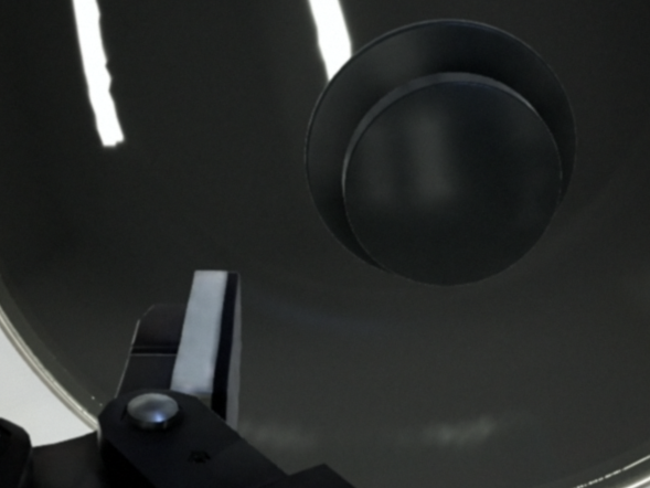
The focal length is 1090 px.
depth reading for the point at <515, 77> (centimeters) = 24.0
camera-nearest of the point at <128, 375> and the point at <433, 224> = point at <128, 375>
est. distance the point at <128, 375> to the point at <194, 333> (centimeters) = 1.0
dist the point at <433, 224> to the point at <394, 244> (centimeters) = 1.0
